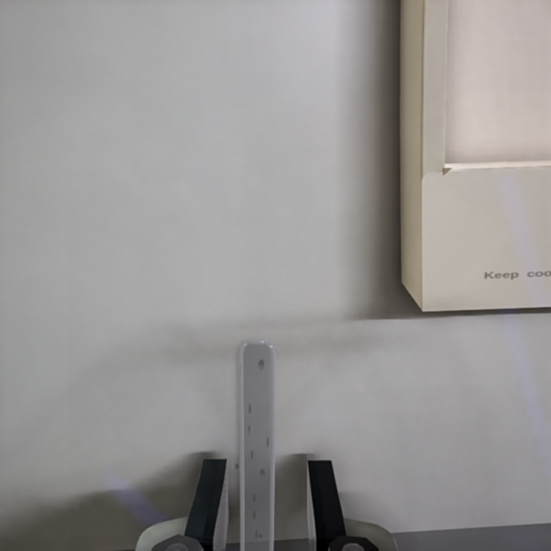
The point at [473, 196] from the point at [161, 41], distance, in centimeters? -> roughly 9 cm
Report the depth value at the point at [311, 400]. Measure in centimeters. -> roughly 17 cm
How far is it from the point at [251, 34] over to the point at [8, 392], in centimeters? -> roughly 13 cm
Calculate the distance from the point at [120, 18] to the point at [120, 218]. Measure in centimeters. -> roughly 5 cm
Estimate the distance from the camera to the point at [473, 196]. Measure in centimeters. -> roughly 13 cm
